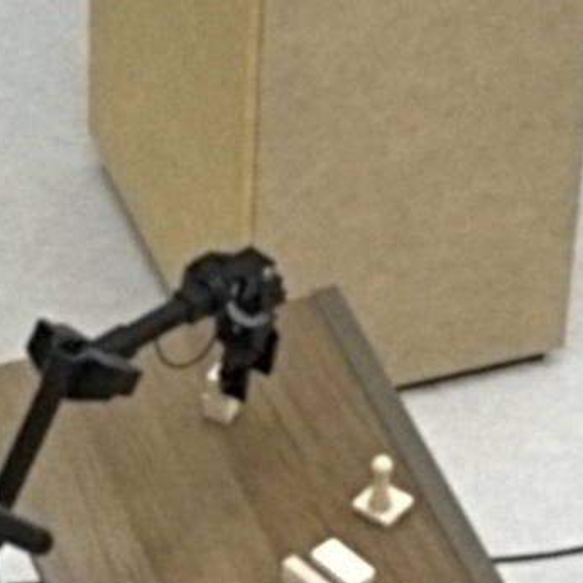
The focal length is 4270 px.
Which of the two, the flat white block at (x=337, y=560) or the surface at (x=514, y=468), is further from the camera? The surface at (x=514, y=468).
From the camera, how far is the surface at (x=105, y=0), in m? 5.67 m.
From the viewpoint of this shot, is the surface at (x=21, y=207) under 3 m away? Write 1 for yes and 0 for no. 0
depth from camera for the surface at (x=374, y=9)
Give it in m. 5.13 m.
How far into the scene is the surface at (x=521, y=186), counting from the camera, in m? 5.41 m.
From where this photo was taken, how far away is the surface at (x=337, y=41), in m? 5.14 m.
